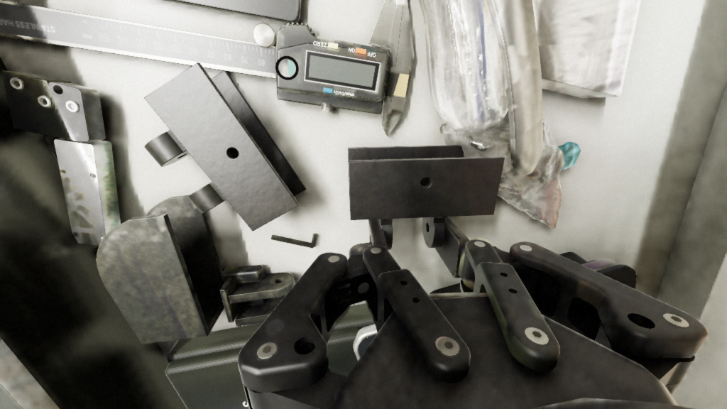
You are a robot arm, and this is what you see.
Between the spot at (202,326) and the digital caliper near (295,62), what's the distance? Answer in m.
0.164 metres
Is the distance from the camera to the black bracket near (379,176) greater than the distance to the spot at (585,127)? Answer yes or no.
no
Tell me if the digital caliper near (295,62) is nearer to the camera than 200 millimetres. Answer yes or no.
yes
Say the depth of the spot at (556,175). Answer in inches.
6.5 inches
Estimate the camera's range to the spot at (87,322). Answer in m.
0.164 metres
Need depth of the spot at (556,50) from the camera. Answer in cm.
13.5 centimetres
